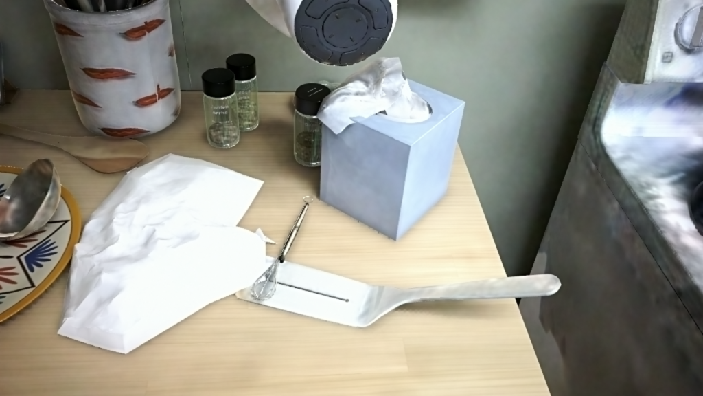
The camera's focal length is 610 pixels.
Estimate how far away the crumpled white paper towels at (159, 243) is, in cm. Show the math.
Actual size ≈ 24.0 cm
Edge pixels: (64, 296), (258, 190)
Apparent size = √((258 - 64)² + (296 - 190)²) = 221 px
Depth = focal length · actual size / apparent size = 610 · 24.0 / 221 = 66.2 cm
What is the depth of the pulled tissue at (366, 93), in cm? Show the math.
Actual size ≈ 9.6 cm
Edge pixels: (321, 103), (408, 85)
Apparent size = √((408 - 321)² + (103 - 85)²) = 89 px
Depth = focal length · actual size / apparent size = 610 · 9.6 / 89 = 65.8 cm
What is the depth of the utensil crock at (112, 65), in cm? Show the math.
Actual size ≈ 13.4 cm
Edge pixels: (66, 72), (175, 57)
Apparent size = √((175 - 66)² + (72 - 57)²) = 110 px
Depth = focal length · actual size / apparent size = 610 · 13.4 / 110 = 74.3 cm
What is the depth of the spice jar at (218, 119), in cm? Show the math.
Actual size ≈ 4.0 cm
Edge pixels: (206, 121), (238, 118)
Apparent size = √((238 - 206)² + (121 - 118)²) = 32 px
Depth = focal length · actual size / apparent size = 610 · 4.0 / 32 = 76.2 cm
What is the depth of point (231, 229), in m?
0.64
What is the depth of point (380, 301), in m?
0.60
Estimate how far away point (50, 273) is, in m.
0.60
